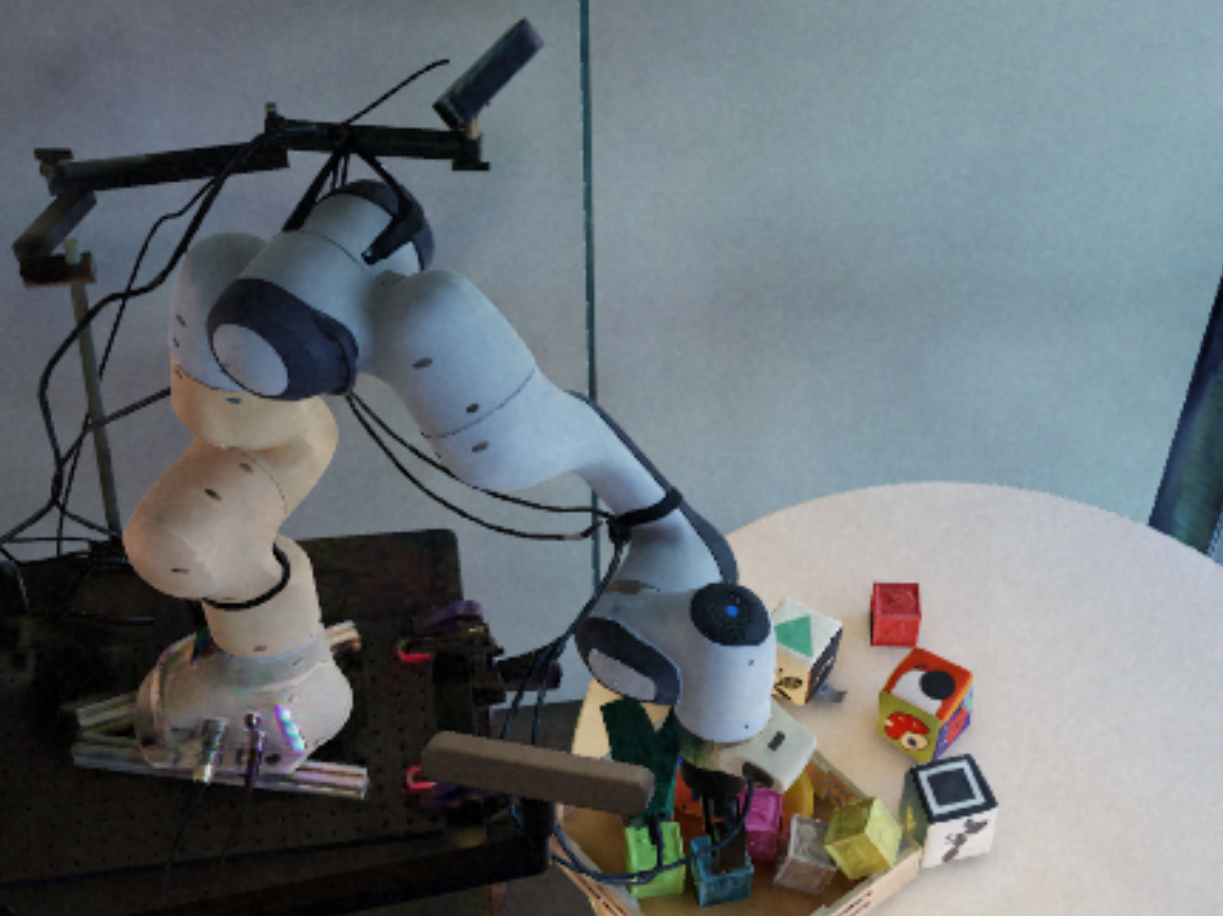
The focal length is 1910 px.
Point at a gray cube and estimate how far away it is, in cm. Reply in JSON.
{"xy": [794, 866], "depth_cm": 194.6}
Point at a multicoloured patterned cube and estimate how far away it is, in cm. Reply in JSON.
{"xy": [914, 689], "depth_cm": 206.2}
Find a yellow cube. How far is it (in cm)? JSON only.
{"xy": [857, 851], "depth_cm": 193.4}
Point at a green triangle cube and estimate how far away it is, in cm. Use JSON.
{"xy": [803, 627], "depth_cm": 210.4}
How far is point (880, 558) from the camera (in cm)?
229.3
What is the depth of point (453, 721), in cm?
212.5
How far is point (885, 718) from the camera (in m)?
2.089
